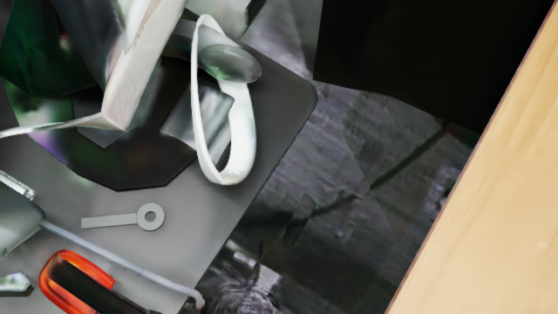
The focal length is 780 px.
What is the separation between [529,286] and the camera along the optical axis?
47.1cm

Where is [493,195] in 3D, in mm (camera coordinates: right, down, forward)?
(134, 24, 489)

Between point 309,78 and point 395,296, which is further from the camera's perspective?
point 309,78

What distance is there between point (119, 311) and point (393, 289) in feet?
3.09

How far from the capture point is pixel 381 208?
1374mm

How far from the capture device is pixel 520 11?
1031 millimetres

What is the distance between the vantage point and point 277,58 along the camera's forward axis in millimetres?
1461

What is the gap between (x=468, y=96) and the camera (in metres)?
1.30

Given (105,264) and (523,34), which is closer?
(105,264)

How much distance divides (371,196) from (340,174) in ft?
0.22

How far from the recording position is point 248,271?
1.33 metres

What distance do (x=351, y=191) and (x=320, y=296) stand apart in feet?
0.63

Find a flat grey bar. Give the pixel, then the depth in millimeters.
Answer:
[108, 222], 496 millimeters

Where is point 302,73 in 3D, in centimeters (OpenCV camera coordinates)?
(4.3, -15.4, 145.3)

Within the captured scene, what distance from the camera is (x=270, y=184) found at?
1384 millimetres

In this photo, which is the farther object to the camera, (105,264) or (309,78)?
(309,78)

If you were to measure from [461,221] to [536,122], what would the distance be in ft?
0.28

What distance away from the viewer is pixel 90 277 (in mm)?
453
